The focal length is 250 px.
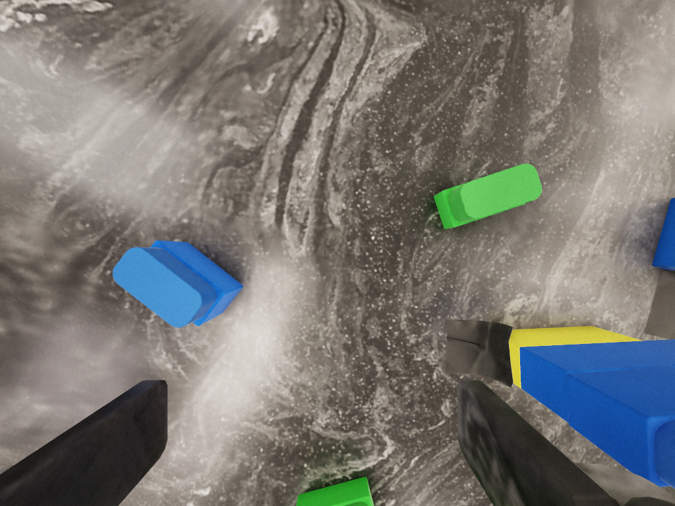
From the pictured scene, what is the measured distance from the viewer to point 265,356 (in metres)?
0.220

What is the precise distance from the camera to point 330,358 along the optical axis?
220 millimetres

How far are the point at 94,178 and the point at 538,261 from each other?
0.397 meters

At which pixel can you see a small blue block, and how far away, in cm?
(162, 275), 16.0 cm

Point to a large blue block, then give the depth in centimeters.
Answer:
(548, 369), 15.9 centimeters

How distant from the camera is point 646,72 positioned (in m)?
0.223

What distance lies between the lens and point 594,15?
222mm

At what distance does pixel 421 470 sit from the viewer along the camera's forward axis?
0.728 feet

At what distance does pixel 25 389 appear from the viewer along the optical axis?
0.712 feet

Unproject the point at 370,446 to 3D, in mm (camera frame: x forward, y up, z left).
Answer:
(221, -172, -30)

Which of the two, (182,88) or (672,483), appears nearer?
(672,483)

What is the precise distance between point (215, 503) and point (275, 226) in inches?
9.85

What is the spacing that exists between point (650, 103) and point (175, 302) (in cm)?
42.2

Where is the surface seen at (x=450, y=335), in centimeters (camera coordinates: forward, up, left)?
(22.1, -7.3, -10.0)

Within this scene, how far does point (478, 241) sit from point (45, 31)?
419 mm

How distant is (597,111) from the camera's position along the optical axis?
222mm

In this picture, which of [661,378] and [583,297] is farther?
[583,297]

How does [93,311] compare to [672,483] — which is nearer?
[672,483]

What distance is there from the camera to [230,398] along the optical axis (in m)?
0.219
